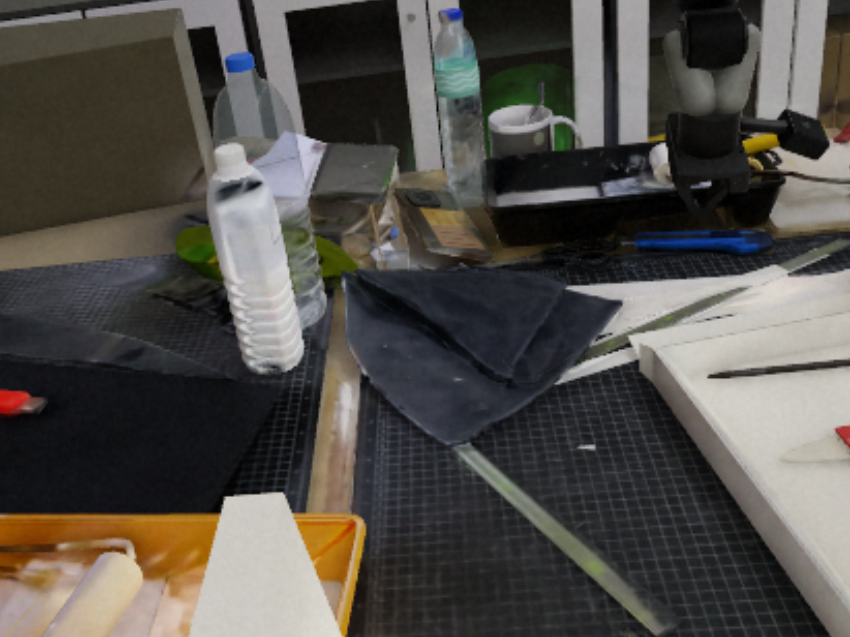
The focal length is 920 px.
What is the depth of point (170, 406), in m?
0.877
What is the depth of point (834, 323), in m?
0.802
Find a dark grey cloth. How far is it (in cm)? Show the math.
Pixel: (431, 362)
Endpoints: (356, 360), (588, 346)
Apparent size = √((588 − 356)² + (360 − 346)²) = 232 px
Physical size ≈ 21.8 cm
Distance = focal length × physical size ÷ apparent size = 920 × 21.8 ÷ 232 = 86.4 cm
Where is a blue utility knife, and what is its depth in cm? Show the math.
Pixel: (726, 243)
Endpoints: (616, 243), (772, 243)
Apparent size = 772 − 616 = 156 px
Physical size ≈ 16.0 cm
Distance = focal length × physical size ÷ apparent size = 920 × 16.0 ÷ 156 = 94.4 cm
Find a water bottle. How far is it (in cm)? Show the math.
Pixel: (462, 141)
Endpoints: (451, 8), (467, 206)
Apparent size = √((467 − 451)² + (206 − 8)²) = 199 px
Physical size ≈ 24.8 cm
Distance = focal length × physical size ÷ apparent size = 920 × 24.8 ÷ 199 = 114.7 cm
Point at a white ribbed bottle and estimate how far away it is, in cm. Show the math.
Pixel: (230, 211)
Endpoints: (223, 275), (286, 260)
Apparent size = √((286 − 223)² + (275 − 260)²) = 65 px
Physical size ≈ 6.0 cm
Distance = focal length × physical size ÷ apparent size = 920 × 6.0 ÷ 65 = 84.9 cm
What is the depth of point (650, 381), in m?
0.811
